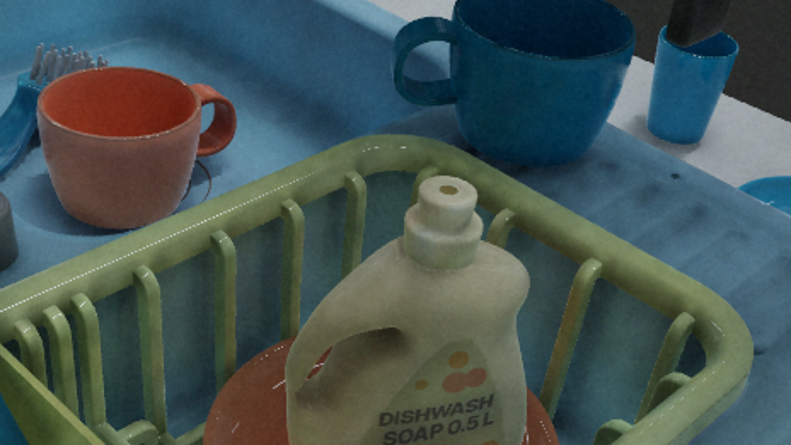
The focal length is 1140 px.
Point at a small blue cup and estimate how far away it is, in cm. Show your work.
Location: (694, 79)
Endpoints: (651, 80), (722, 91)
Apparent size = √((722 − 651)² + (91 − 80)²) = 72 px
Physical size ≈ 3.6 cm
Distance = focal length × physical size / apparent size = 1140 × 3.6 / 72 = 57.0 cm
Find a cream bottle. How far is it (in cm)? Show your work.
Location: (438, 384)
Endpoints: (284, 374), (524, 380)
Apparent size = √((524 − 284)² + (380 − 374)²) = 240 px
Physical size ≈ 6.0 cm
Distance = focal length × physical size / apparent size = 1140 × 6.0 / 240 = 28.5 cm
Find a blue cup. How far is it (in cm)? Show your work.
Location: (513, 55)
Endpoints: (400, 29), (616, 101)
Apparent size = √((616 − 400)² + (101 − 29)²) = 228 px
Physical size ≈ 7.0 cm
Distance = focal length × physical size / apparent size = 1140 × 7.0 / 228 = 35.0 cm
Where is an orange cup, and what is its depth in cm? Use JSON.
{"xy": [115, 179], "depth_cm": 39.6}
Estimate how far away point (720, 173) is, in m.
0.579
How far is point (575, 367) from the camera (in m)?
0.340
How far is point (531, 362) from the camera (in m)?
0.352
